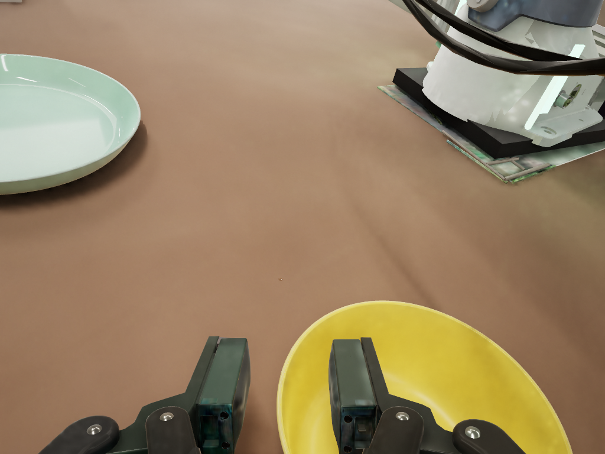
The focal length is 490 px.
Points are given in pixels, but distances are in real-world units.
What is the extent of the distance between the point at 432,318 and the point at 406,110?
1.150 feet

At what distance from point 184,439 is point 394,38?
0.720 metres

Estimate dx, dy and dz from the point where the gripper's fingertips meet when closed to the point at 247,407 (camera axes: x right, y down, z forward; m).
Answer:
(-0.021, 0.032, 0.033)

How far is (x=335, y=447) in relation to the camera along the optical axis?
0.220 metres

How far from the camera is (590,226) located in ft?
1.387

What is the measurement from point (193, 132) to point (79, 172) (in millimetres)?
120

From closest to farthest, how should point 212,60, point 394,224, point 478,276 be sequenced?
1. point 478,276
2. point 394,224
3. point 212,60

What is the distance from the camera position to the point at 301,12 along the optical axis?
74.3cm

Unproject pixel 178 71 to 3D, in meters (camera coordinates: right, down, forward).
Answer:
(-0.128, -0.159, 0.498)

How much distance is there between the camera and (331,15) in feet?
2.503

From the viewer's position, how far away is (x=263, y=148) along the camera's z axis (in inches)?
16.37

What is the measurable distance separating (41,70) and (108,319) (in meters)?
0.273

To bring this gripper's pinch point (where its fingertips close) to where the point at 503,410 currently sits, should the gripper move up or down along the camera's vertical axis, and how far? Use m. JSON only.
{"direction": "down", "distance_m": 0.031}

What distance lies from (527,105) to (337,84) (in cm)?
20.3

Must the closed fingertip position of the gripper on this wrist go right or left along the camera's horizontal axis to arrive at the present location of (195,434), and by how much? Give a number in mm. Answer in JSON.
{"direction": "left", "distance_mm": 28}

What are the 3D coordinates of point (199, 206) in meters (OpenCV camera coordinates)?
(-0.072, -0.014, 0.339)

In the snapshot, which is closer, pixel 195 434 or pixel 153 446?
pixel 153 446

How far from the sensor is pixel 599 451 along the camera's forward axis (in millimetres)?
250

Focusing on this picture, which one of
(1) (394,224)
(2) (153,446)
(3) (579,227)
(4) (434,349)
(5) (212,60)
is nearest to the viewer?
(2) (153,446)

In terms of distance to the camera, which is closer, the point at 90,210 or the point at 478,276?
the point at 90,210

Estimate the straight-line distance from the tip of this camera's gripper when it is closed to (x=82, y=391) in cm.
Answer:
10.0

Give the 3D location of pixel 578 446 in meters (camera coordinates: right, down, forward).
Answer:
(0.142, 0.113, 0.250)

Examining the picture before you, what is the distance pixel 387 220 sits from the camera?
0.370 metres

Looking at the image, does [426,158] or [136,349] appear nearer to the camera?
[136,349]

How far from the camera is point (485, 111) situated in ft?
1.592

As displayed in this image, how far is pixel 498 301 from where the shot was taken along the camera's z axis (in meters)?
0.324

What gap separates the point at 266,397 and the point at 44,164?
22.6 cm
